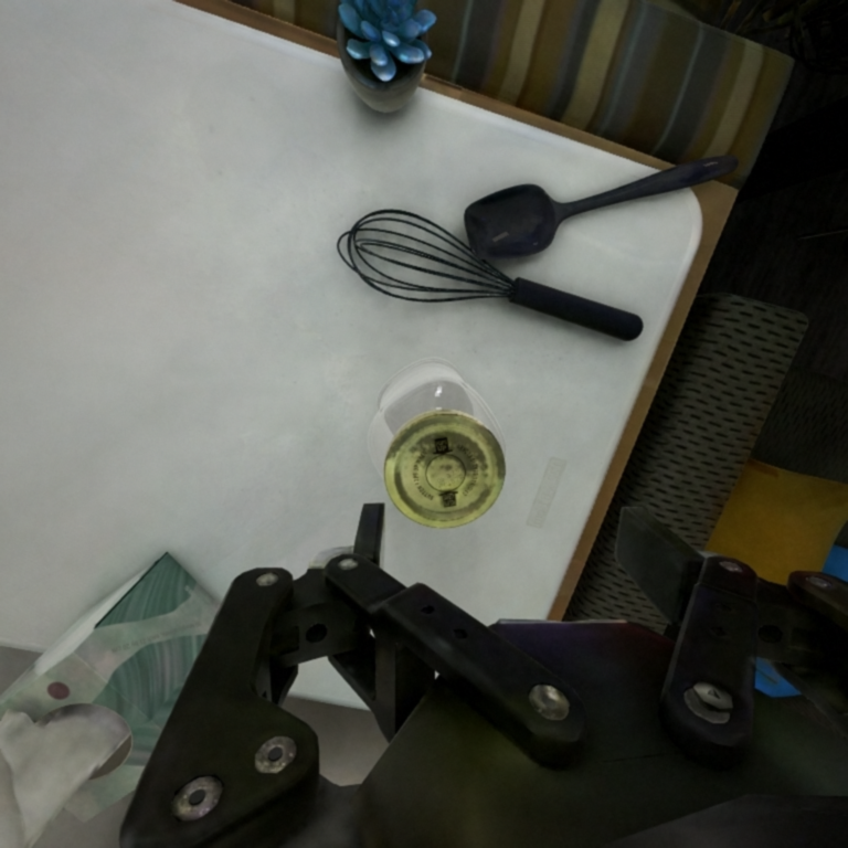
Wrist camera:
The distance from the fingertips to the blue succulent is 307 millimetres.
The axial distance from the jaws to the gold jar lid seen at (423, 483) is 63 millimetres.
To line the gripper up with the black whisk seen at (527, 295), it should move 67 millimetres to the right and 89 millimetres up.
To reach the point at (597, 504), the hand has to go right.
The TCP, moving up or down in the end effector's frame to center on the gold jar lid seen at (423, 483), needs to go 13 millimetres down.
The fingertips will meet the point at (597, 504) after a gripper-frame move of 177 millimetres to the right, 129 millimetres down and 276 millimetres forward.
